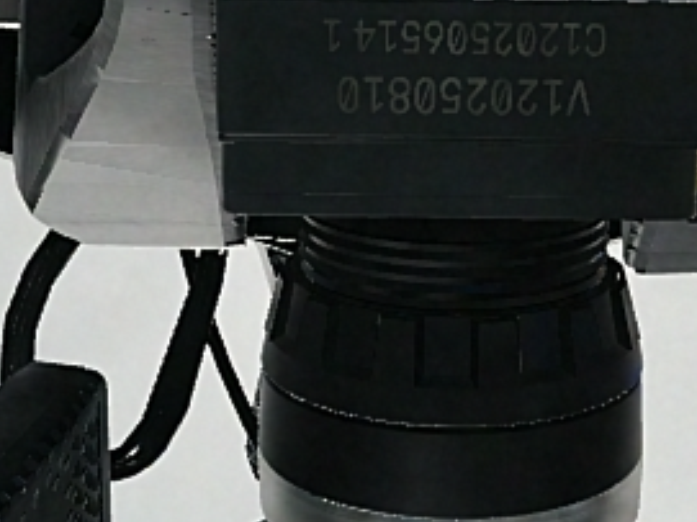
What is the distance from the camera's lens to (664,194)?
103 millimetres

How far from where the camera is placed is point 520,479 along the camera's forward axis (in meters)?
0.108

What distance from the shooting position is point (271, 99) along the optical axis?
0.101 m

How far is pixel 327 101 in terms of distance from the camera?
0.333ft

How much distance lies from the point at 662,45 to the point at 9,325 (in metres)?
0.147

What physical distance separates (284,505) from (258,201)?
2.4 cm

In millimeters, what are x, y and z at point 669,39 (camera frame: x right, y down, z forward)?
(20, -14, 99)

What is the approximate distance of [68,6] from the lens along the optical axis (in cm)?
16.6

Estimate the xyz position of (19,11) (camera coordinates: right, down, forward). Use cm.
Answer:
(-3.5, -2.7, 17.5)

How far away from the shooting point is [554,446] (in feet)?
0.355

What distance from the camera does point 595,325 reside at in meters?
0.109

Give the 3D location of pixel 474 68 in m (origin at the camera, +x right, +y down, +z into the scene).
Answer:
(0.008, -0.012, 0.100)

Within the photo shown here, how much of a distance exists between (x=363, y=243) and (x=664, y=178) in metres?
0.021

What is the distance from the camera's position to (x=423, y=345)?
0.107 meters

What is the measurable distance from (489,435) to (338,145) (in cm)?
2.2

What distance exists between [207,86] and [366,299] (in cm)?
3.4

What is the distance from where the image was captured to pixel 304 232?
116mm
